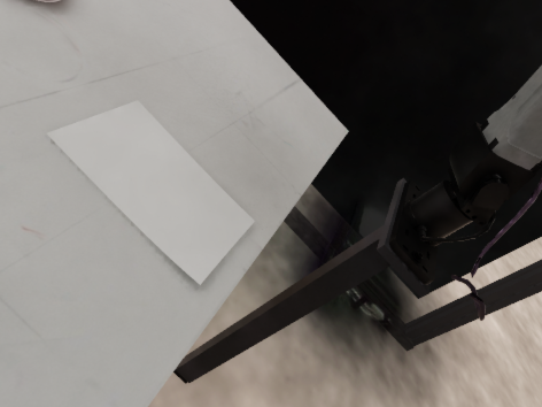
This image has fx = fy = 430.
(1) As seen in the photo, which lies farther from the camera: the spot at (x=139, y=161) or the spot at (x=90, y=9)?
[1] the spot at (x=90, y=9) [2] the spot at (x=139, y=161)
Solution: 1
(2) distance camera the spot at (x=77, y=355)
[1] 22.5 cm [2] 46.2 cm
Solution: 1
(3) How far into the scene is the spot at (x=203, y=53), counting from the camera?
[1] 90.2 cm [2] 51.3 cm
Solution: 2
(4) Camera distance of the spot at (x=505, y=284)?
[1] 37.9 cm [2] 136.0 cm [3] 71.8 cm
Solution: 2
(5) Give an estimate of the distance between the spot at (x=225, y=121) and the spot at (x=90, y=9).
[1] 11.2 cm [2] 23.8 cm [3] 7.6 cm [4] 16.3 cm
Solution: 4
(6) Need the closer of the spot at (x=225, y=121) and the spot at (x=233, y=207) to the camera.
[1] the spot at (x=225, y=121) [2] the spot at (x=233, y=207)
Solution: 2
